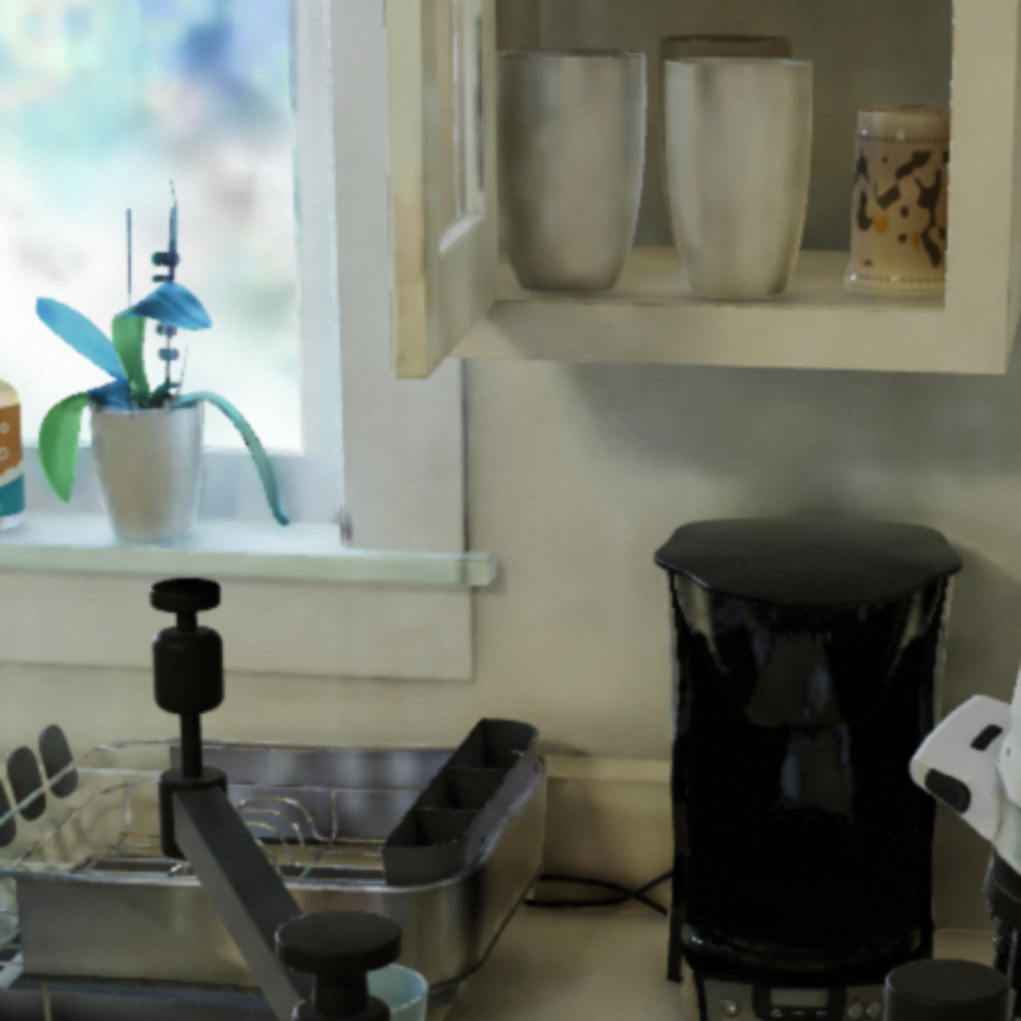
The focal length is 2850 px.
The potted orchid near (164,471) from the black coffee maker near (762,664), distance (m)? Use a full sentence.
The actual distance between the potted orchid near (164,471) and the black coffee maker near (762,664) is close to 0.54 m.
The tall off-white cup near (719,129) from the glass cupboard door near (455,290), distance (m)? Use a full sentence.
The actual distance between the tall off-white cup near (719,129) and the glass cupboard door near (455,290) is close to 0.26 m.
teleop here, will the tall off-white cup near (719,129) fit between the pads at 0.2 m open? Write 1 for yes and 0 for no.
1
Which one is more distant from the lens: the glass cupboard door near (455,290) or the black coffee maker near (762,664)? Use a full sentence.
Measured from the camera, the farther of the glass cupboard door near (455,290) and the black coffee maker near (762,664) is the black coffee maker.
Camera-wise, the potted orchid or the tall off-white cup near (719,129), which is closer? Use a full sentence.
Comparing how far the potted orchid and the tall off-white cup near (719,129) are from the camera, the nearer is the tall off-white cup.
